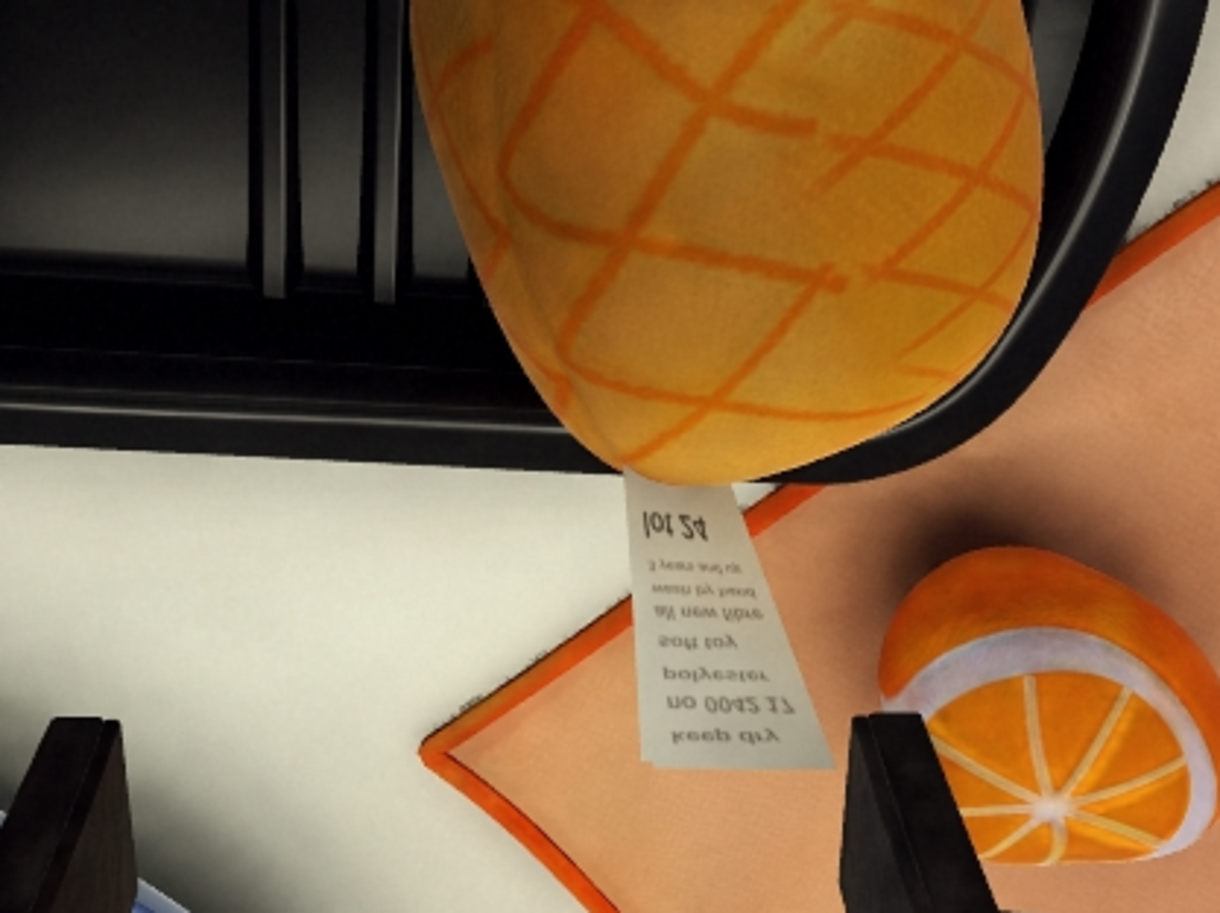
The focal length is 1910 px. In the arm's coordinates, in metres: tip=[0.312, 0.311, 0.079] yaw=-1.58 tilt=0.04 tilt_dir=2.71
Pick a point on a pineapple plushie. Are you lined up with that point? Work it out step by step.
Pineapple plushie: pixel (846, 144)
Spot straight below the gripper: (508, 377)
Offset right in the picture ≈ 0.040 m
Offset up in the picture ≈ 0.052 m
Picture right, in the arm's axes = (cos(yaw), sin(yaw)) = (cos(-1.58), sin(-1.58)) = (-0.009, -1.000)
Picture up, in the arm's axes = (-sin(yaw), cos(yaw)) = (1.000, -0.009)
Move = offset right · picture right + offset up · picture up = 0.040 · (-0.009, -1.000) + 0.052 · (1.000, -0.009) = (0.052, -0.040) m
New position = tip + move = (0.312, 0.311) + (0.052, -0.040) = (0.364, 0.271) m
Distance to move = √(0.052² + (-0.040)²) = 0.066 m
Lined up (within 0.02 m)? 0.066 ≥ 0.02, so no
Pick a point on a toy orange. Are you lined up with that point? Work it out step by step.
Toy orange: pixel (1060, 738)
Spot straight below the gripper: (508, 377)
Offset right in the picture ≈ 0.083 m
Offset up in the picture ≈ -0.046 m
Picture right, in the arm's axes = (cos(yaw), sin(yaw)) = (cos(-1.58), sin(-1.58)) = (-0.009, -1.000)
Picture up, in the arm's axes = (-sin(yaw), cos(yaw)) = (1.000, -0.009)
Move = offset right · picture right + offset up · picture up = 0.083 · (-0.009, -1.000) + (-0.046) · (1.000, -0.009) = (-0.047, -0.083) m
New position = tip + move = (0.312, 0.311) + (-0.047, -0.083) = (0.265, 0.228) m
Distance to move = √((-0.047)² + (-0.083)²) = 0.095 m
Lined up (within 0.02 m)? 0.095 ≥ 0.02, so no
